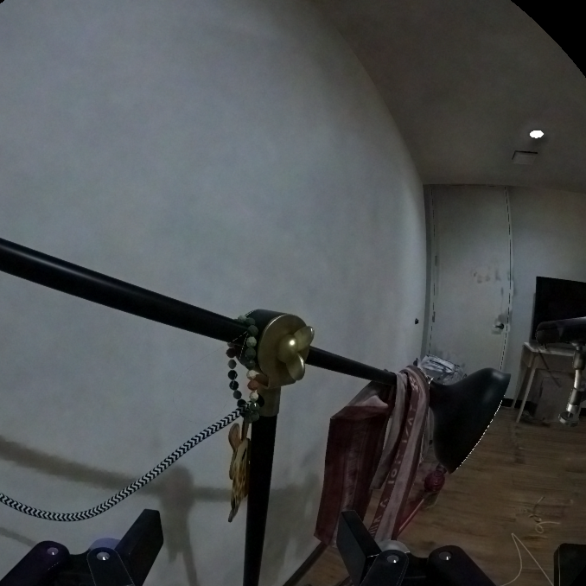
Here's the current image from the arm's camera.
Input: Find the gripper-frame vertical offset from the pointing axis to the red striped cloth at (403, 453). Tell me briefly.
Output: Move 5.1 cm down.
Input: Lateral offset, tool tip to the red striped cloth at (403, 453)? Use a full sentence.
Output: The off-center distance of the red striped cloth at (403, 453) from the gripper centerline is 19.2 cm to the right.
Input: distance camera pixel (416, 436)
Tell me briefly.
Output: Pixel (416, 436) sits 31.7 cm from the camera.
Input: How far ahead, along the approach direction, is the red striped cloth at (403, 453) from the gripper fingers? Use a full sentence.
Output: The along-axis distance from the fingertips to the red striped cloth at (403, 453) works out to 19.3 cm.
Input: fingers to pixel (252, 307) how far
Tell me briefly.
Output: Pixel (252, 307) is located 38.6 cm from the end effector's fingertips.
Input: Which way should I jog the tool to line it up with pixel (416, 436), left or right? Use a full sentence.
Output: The lateral correction needed for pixel (416, 436) is to the right.
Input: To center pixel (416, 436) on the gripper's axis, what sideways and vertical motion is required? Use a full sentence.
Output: Move the gripper 21.8 cm to the right and 3.4 cm down.
